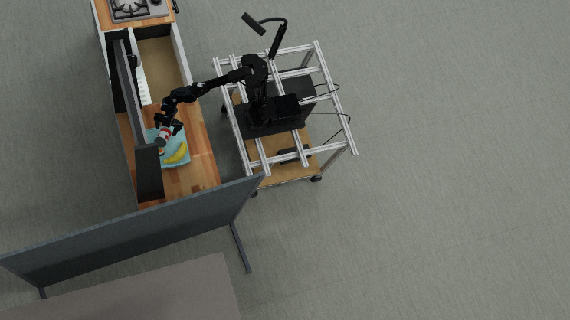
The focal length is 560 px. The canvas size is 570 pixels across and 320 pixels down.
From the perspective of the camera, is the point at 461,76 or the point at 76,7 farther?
the point at 461,76

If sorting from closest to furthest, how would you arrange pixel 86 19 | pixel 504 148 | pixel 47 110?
pixel 47 110, pixel 86 19, pixel 504 148

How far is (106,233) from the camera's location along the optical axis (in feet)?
5.607

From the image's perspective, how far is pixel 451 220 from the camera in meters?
2.669

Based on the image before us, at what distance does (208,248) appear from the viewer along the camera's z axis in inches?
92.91

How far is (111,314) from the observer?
5.504 ft

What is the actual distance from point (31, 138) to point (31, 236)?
427mm

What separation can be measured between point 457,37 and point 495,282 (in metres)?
1.296

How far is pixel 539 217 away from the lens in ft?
9.141

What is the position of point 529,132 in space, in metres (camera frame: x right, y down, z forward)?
(1.258, -0.144, 2.940)

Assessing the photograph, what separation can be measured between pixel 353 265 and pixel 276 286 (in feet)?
1.201

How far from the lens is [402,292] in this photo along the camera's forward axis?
8.191ft

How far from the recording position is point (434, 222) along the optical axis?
2.645 metres

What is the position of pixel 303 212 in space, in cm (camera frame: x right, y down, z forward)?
(8.0, 23.6, 251.2)

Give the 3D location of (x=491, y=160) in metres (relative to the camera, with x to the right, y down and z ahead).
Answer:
(1.025, 0.002, 2.830)

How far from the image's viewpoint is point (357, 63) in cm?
283.8

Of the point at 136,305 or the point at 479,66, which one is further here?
the point at 479,66

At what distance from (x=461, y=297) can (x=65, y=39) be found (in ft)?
7.072

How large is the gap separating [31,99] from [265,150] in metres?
1.051

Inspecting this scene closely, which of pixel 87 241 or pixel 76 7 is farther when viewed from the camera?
pixel 76 7

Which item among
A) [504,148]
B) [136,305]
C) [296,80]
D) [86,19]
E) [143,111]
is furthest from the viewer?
[504,148]

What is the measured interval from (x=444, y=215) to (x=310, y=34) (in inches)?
43.44

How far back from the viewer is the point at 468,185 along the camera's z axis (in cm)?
275.3
